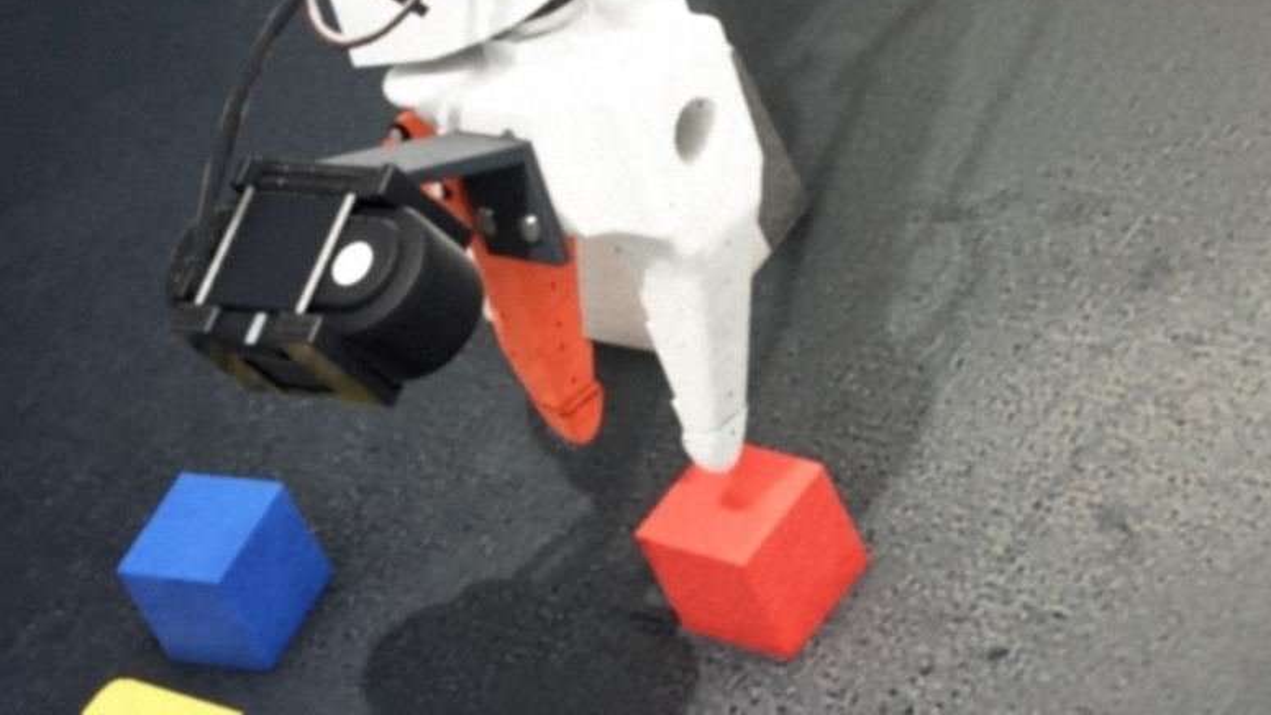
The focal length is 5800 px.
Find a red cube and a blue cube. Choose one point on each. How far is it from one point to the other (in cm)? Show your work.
Red cube: at (738, 528), depth ≈ 119.7 cm
Blue cube: at (228, 602), depth ≈ 124.9 cm
Offset in the image plane ≈ 11.3 cm
Depth offset = 124.9 - 119.7 = 5.2 cm
Straight-line distance = √(offset in the image plane² + depth offset²) = √(11.3² + 5.2²) = 12.4 cm
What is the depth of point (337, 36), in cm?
113.8
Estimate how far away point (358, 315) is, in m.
1.086
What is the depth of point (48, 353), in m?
1.380
